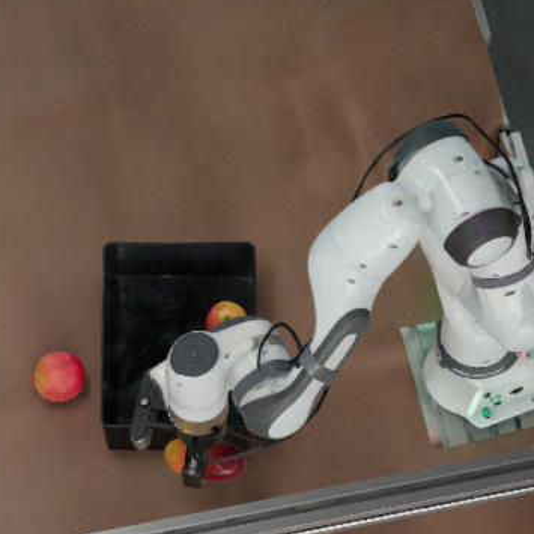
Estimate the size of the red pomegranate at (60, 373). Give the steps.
Physical span: about 8.2 cm
Edges: (41, 395), (76, 357)
Span in the image = sqrt((76 - 41)^2 + (395 - 357)^2) = 52 px
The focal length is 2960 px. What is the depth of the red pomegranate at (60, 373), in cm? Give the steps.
Distance from the camera = focal length * physical span / span in the image = 2960 * 8.2 / 52 = 466.8 cm
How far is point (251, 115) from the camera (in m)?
4.93
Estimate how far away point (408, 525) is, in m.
4.57
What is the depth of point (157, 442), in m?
4.61
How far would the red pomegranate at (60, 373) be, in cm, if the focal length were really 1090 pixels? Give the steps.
Distance from the camera = focal length * physical span / span in the image = 1090 * 8.2 / 52 = 171.9 cm
